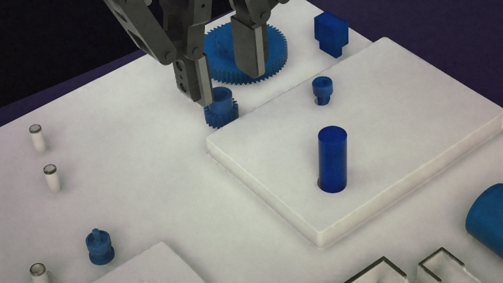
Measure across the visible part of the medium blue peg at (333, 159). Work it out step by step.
Real size: about 1.6 cm
Edges: (318, 159), (346, 159)
Size in pixels = 346 - 318 = 28 px
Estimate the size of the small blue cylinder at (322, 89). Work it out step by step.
Real size: about 1.8 cm
Edges: (321, 76), (324, 105)
Size in pixels = sqrt((324 - 321)^2 + (105 - 76)^2) = 29 px
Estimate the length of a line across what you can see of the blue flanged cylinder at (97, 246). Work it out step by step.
Real size: about 1.3 cm
Edges: (87, 249), (111, 244)
Size in pixels = sqrt((111 - 87)^2 + (249 - 244)^2) = 25 px
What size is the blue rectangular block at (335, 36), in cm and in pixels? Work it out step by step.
Real size: about 2.6 cm
Edges: (314, 25), (348, 43)
Size in pixels = sqrt((348 - 314)^2 + (43 - 25)^2) = 38 px
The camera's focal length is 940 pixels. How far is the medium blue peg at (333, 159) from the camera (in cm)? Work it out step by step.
Distance from the camera = focal length * real size / size in pixels = 940 * 1.6 / 28 = 53.7 cm
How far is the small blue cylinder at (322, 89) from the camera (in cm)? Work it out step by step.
Distance from the camera = focal length * real size / size in pixels = 940 * 1.8 / 29 = 58.3 cm
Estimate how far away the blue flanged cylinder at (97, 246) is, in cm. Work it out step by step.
Distance from the camera = focal length * real size / size in pixels = 940 * 1.3 / 25 = 48.9 cm
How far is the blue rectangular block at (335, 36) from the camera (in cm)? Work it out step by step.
Distance from the camera = focal length * real size / size in pixels = 940 * 2.6 / 38 = 64.3 cm
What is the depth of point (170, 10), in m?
0.536
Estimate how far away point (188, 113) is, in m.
0.613
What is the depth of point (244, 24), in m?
0.568
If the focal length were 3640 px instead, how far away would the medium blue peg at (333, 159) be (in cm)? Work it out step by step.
Distance from the camera = focal length * real size / size in pixels = 3640 * 1.6 / 28 = 208.0 cm
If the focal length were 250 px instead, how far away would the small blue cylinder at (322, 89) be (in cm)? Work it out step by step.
Distance from the camera = focal length * real size / size in pixels = 250 * 1.8 / 29 = 15.5 cm
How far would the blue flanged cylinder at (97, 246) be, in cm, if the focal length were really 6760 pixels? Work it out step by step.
Distance from the camera = focal length * real size / size in pixels = 6760 * 1.3 / 25 = 351.5 cm
